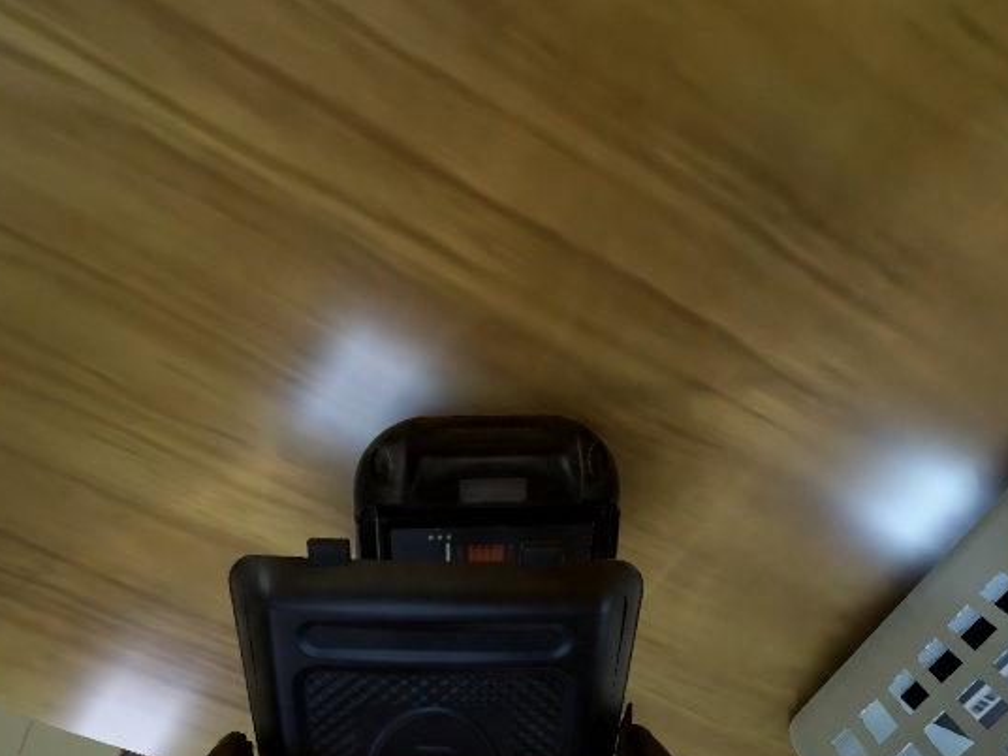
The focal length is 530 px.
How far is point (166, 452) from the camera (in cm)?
14.4
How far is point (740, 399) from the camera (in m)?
0.145
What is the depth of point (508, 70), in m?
0.117
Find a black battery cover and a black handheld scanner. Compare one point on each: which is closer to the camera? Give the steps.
Black battery cover: pixel (352, 679), depth ≈ 7.8 cm
Black handheld scanner: pixel (403, 471), depth ≈ 12.2 cm
Comparison: 7.8 < 12.2
Closer: black battery cover
